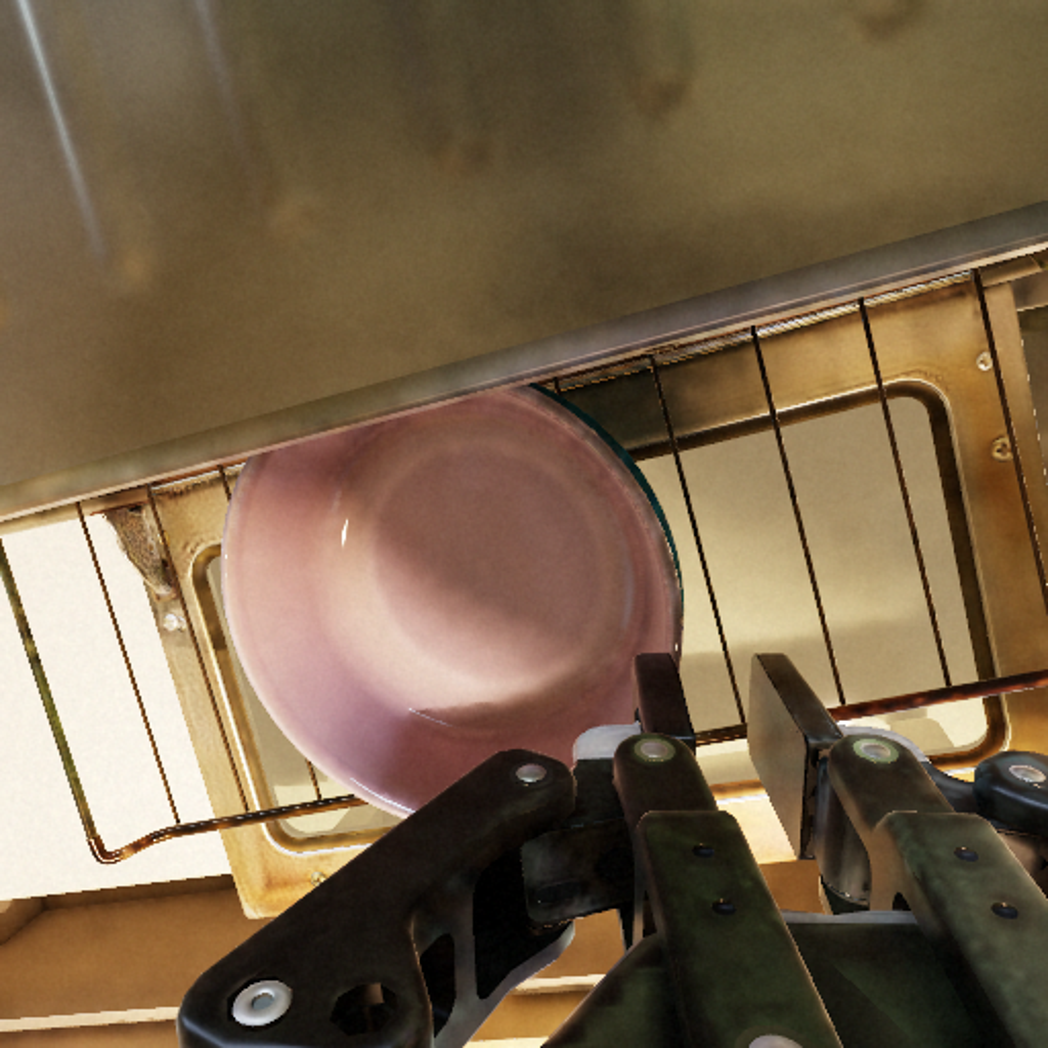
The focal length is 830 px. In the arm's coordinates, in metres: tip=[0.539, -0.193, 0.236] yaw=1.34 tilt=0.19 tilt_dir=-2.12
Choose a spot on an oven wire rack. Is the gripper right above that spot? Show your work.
Oven wire rack: at (33, 664)
Spot straight below the gripper: (706, 550)
Error right in the image ≈ -0.205 m
Error up in the image ≈ -0.021 m
Image right, in the arm's axes = (cos(yaw), sin(yaw)) = (cos(1.34), sin(1.34)) = (0.229, 0.973)
Image up, in the arm's axes = (-sin(yaw), cos(yaw)) = (-0.973, 0.229)
Move = error right × image right + error up × image up = -0.205 × (0.229, 0.973) + (-0.021) × (-0.973, 0.229) = (-0.027, -0.204) m
New position = tip + move = (0.539, -0.193) + (-0.027, -0.204) = (0.512, -0.397) m
Distance to move = √((-0.027)² + (-0.204)²) = 0.206 m
Lined up (within 0.02 m)? 0.206 ≥ 0.02, so no
